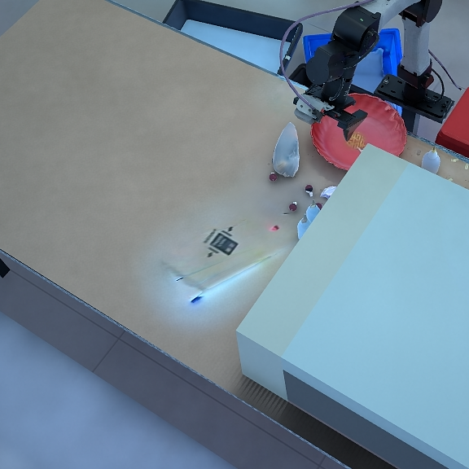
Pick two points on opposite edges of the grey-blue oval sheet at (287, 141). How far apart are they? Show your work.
Actual span ≈ 14.2 cm
Edge pixels: (284, 175), (289, 122)
Apparent span = √((289 − 284)² + (175 − 122)²) = 53 px
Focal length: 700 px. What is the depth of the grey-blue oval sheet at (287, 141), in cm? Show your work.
Depth = focal length × actual span / apparent span = 700 × 14.2 / 53 = 187.5 cm
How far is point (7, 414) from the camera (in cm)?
226.5
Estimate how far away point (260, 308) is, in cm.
132.7
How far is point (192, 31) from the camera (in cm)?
243.7
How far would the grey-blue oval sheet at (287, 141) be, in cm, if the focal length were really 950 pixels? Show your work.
Depth = focal length × actual span / apparent span = 950 × 14.2 / 53 = 254.5 cm
